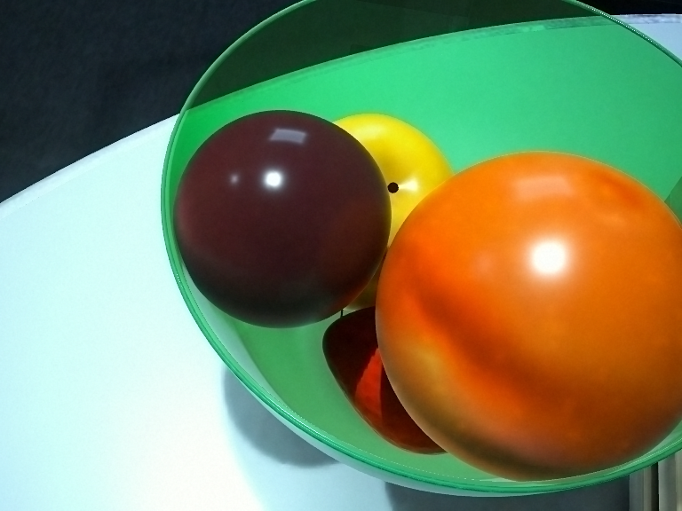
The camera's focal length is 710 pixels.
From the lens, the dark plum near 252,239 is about 14.9 cm away.
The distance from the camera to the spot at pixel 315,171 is 15.2 cm.
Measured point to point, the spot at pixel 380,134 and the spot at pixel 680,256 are 9.6 cm apart.
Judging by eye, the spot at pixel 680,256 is 13.4 cm from the camera.
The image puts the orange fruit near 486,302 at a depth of 13.0 cm.
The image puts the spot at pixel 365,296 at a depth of 20.6 cm.
